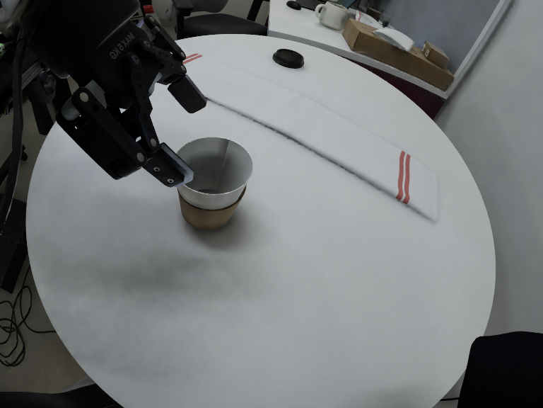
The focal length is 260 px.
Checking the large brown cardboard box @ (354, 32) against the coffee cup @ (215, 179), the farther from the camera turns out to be the large brown cardboard box.
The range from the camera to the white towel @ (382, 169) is 42.2 cm.
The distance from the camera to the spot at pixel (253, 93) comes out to 46.1 cm.
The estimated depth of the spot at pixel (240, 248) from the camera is 29.6 cm.
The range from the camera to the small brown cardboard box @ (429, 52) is 74.0 cm.
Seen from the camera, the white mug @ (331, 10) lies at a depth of 80.7 cm.
